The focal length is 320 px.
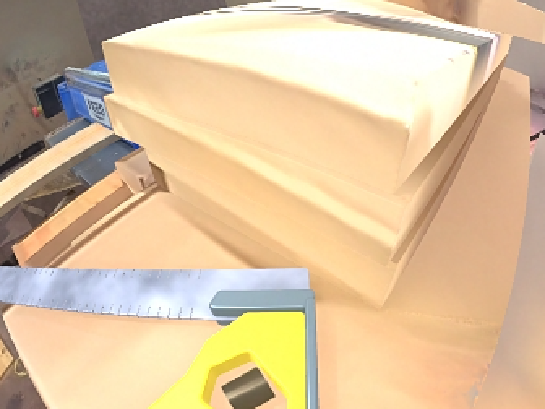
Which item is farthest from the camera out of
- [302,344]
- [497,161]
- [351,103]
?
[497,161]

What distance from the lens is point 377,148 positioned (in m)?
0.086

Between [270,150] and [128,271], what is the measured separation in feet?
0.295

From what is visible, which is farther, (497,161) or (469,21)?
(497,161)

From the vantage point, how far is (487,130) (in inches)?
10.16

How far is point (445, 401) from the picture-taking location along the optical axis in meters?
0.093

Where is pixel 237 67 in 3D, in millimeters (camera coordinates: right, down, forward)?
(-12, -46, 102)

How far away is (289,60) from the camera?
0.088 meters

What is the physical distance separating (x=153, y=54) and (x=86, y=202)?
260 mm

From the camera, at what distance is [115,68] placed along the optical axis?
15.5cm

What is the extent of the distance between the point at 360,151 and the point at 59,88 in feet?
4.036

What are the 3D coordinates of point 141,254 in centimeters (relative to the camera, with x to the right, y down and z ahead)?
(-6.9, 2.5, 15.9)

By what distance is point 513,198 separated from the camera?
0.595 feet

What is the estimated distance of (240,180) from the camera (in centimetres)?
13.3

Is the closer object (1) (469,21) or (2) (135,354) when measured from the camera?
(2) (135,354)

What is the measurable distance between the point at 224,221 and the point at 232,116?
6.9cm

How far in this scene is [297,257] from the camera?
5.70 inches
